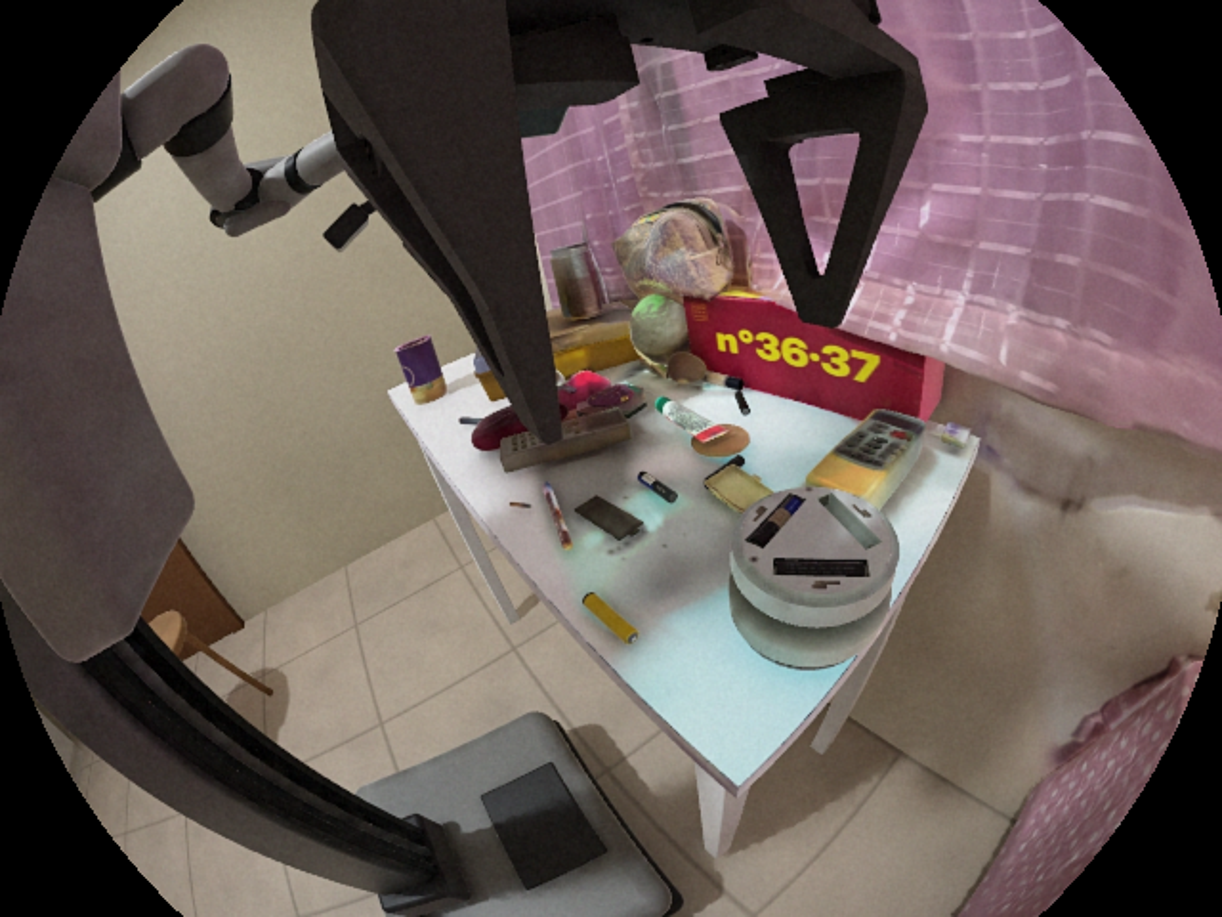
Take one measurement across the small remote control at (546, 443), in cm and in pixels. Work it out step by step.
True size ≈ 13.1 cm
Endpoints: (500, 456), (627, 421)
Size in the image = √((627 − 500)² + (456 − 421)²) = 132 px
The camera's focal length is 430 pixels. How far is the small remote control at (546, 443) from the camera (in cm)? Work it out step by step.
Depth = focal length × true size ÷ size in the image = 430 × 13.1 ÷ 132 = 42.7 cm
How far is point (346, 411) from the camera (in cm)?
138.8
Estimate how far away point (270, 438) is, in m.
1.229
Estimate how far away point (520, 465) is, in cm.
42.4
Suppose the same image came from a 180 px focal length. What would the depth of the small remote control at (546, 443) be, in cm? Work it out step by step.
Depth = focal length × true size ÷ size in the image = 180 × 13.1 ÷ 132 = 17.9 cm
